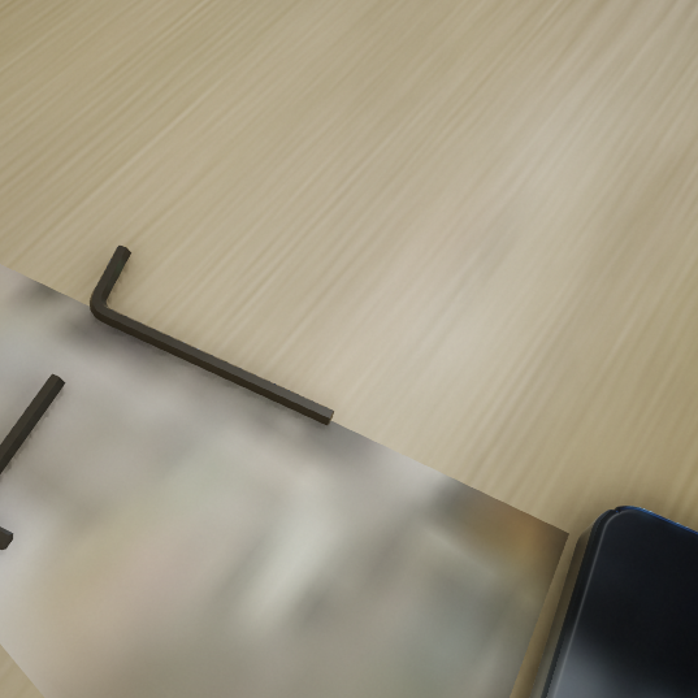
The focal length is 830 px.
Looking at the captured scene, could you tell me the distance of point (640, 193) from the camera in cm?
21.4

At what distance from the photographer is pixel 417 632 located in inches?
6.06

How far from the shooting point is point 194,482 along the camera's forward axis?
165 mm

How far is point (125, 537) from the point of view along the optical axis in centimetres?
15.8

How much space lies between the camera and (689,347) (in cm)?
19.1

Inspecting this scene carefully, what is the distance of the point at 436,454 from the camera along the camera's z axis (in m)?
0.17

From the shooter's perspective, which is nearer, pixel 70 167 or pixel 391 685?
pixel 391 685

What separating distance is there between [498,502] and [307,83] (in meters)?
0.12

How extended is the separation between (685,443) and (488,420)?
4.3cm

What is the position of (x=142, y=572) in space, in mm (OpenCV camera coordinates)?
(-39, 42, 155)

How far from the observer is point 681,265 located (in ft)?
0.67

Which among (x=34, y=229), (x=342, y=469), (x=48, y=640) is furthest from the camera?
(x=34, y=229)

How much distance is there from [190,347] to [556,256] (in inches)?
3.55

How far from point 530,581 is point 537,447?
0.03m

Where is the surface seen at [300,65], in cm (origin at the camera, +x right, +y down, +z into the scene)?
(-1.3, -7.7, 22.8)

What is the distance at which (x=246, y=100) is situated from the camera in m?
0.22

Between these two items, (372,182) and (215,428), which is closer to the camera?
(215,428)
